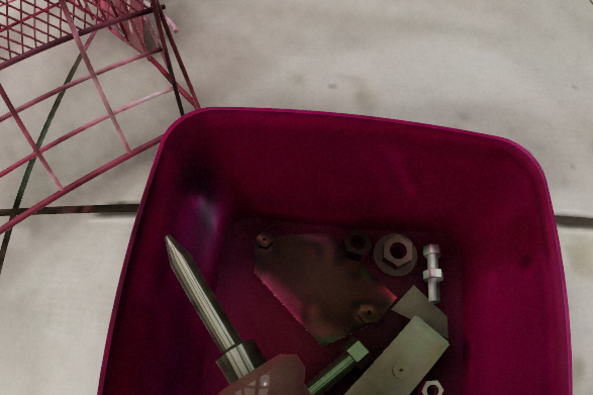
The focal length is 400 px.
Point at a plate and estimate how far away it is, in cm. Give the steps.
Location: (308, 283)
Edges: (270, 233), (364, 327)
Span in the image = √((364 - 270)² + (327 - 233)²) = 133 px
True span ≈ 6.2 cm
Depth = focal length × true span / span in the image = 400 × 6.2 / 133 = 18.6 cm
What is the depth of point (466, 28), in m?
0.26
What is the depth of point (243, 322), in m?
0.17
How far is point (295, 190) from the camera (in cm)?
17.0
